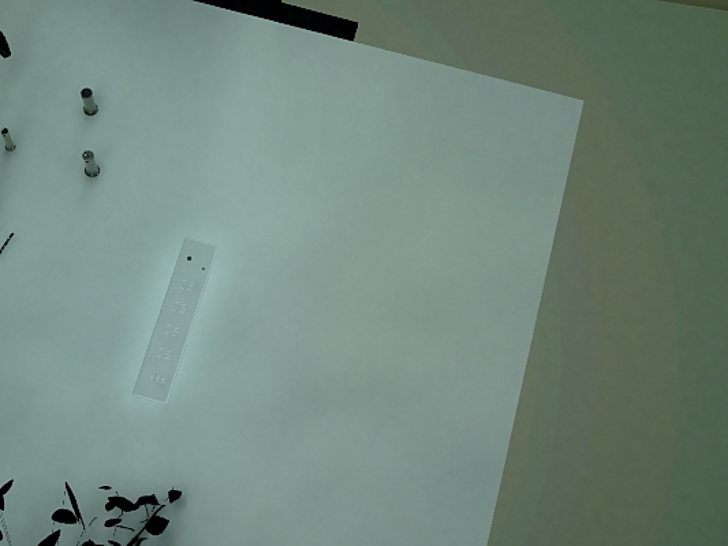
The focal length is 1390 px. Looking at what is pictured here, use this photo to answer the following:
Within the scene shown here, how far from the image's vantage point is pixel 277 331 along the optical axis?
7.684ft

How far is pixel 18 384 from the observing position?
89.75 inches

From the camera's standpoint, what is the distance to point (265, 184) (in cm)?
243.2

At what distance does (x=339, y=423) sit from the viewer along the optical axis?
7.529 ft

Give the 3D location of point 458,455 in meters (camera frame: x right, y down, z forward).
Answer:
(0.155, 0.300, 2.291)

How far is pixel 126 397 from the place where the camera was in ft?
7.495

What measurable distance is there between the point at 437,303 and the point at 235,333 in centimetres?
34.8

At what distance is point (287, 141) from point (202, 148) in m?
0.150

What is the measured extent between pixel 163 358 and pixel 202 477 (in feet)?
0.692

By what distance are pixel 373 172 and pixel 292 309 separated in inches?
11.49

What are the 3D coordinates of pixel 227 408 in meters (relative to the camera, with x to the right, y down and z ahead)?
(-0.225, 0.224, 2.290)

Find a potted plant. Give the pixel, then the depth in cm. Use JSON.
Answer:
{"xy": [123, 504], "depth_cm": 216.5}

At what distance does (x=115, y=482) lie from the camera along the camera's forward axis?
2236 mm

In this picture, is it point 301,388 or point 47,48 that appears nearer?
point 301,388

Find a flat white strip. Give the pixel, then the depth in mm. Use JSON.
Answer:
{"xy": [178, 298], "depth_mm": 2346}

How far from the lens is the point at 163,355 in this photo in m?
2.310

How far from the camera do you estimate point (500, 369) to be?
92.38 inches

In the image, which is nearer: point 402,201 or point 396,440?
point 396,440

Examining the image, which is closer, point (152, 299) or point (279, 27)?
point (152, 299)
